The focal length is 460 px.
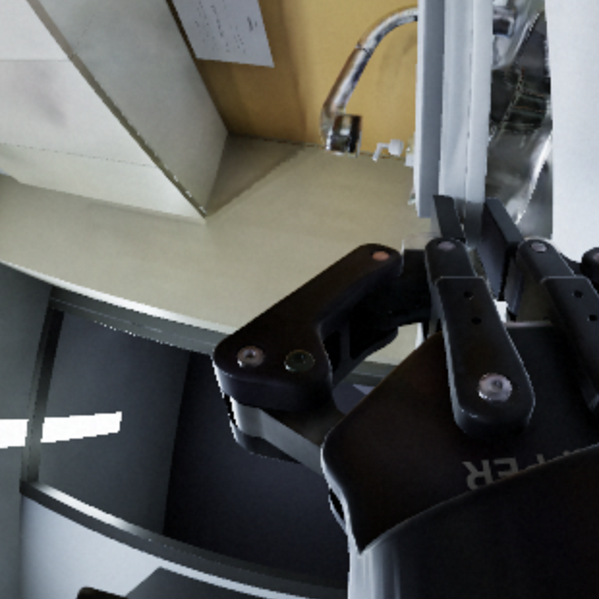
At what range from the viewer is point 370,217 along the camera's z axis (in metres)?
1.318

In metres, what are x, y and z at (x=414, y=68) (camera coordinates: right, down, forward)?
(0.248, -0.512, 0.901)

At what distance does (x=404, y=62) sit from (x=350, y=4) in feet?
0.666

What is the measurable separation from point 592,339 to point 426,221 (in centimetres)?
128.0

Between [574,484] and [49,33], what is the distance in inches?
30.64

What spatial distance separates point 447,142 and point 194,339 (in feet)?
6.497

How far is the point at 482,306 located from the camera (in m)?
0.088

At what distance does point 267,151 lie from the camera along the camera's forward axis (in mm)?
1397

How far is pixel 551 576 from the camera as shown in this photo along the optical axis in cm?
3.1

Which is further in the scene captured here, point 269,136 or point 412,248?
point 269,136

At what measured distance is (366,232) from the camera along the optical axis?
1.312 metres

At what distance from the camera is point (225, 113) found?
4.289ft

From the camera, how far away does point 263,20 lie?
853 mm

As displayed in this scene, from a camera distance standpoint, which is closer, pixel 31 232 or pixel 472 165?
pixel 472 165

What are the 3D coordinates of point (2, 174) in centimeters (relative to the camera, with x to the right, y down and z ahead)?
(-121.5, -42.0, 154.1)

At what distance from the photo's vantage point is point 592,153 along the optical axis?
0.800 ft

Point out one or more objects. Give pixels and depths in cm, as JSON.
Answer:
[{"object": "sink faucet", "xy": [339, 134], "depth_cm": 58.1}]

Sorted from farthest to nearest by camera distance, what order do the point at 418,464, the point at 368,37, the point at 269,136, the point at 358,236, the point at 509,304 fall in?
the point at 269,136 > the point at 358,236 > the point at 368,37 > the point at 509,304 > the point at 418,464
